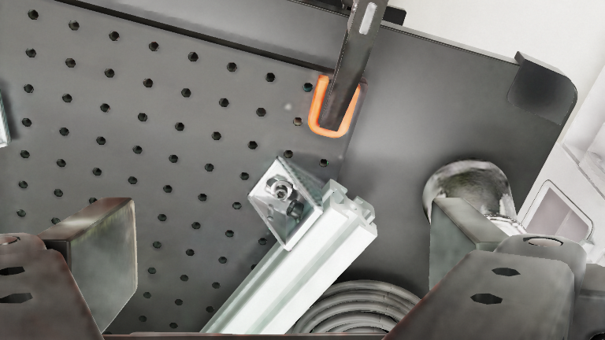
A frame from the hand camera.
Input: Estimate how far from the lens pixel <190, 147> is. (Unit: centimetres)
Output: 41.6
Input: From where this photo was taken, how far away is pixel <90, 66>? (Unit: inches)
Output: 15.4
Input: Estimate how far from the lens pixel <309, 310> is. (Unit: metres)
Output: 0.472
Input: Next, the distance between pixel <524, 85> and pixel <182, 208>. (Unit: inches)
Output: 10.0
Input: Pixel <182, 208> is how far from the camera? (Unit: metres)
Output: 0.440
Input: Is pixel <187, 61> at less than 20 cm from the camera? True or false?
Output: False
